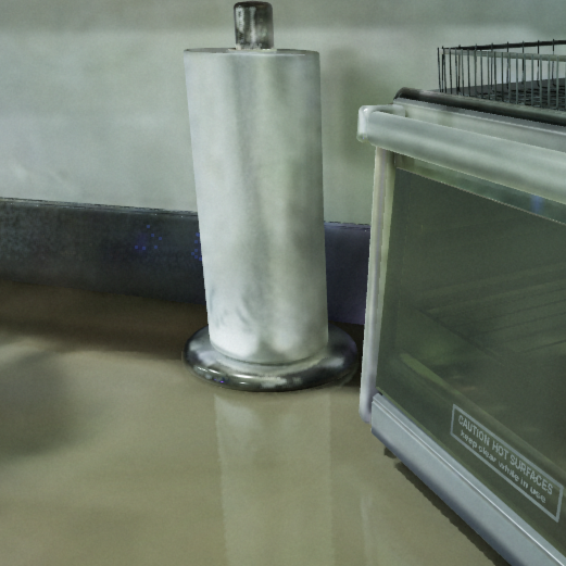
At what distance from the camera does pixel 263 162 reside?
2.179 feet

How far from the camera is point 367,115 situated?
19.16 inches

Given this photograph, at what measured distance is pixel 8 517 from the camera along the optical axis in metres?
0.562

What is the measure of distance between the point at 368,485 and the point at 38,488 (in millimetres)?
254

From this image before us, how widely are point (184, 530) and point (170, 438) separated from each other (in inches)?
5.02

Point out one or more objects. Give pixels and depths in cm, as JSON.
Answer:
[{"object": "paper towel holder", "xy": [304, 370], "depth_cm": 72.6}, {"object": "paper towel roll", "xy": [269, 107], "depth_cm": 64.8}]

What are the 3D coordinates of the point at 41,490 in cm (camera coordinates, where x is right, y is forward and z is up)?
(-18.4, 59.2, -15.9)

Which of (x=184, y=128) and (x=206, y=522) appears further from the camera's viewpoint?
(x=184, y=128)

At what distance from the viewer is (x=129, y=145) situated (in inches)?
37.21

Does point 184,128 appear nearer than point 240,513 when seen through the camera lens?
No

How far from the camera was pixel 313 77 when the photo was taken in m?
0.668

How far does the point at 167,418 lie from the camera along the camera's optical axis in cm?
68.6

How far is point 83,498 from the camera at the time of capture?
57.9cm

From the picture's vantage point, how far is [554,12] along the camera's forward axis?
0.704 m

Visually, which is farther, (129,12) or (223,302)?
(129,12)

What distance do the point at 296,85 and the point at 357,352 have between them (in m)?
0.280

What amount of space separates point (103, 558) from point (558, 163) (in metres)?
0.384

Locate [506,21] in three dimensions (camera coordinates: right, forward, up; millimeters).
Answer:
(213, 723, 250)
